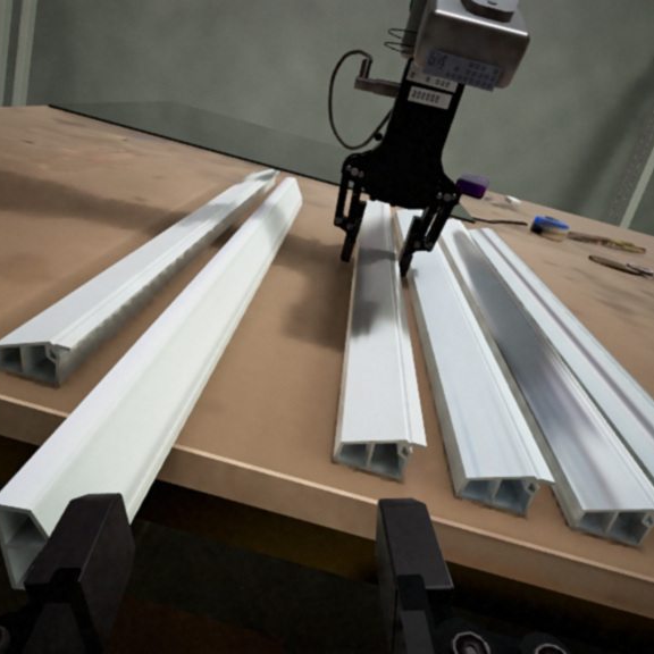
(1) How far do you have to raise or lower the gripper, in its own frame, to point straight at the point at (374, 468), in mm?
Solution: Down 61 millimeters.
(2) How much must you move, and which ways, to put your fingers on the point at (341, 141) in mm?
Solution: Right 46 millimeters, up 23 millimeters, forward 407 millimeters.
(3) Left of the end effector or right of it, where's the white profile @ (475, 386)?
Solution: Right.
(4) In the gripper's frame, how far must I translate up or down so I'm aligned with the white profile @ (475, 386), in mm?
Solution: Down 61 millimeters.
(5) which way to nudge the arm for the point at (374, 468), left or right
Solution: Right.
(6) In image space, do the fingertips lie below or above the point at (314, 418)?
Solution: Below.
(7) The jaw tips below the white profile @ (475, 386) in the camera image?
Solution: Yes.
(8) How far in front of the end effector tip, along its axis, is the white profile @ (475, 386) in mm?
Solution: ~143 millimeters.
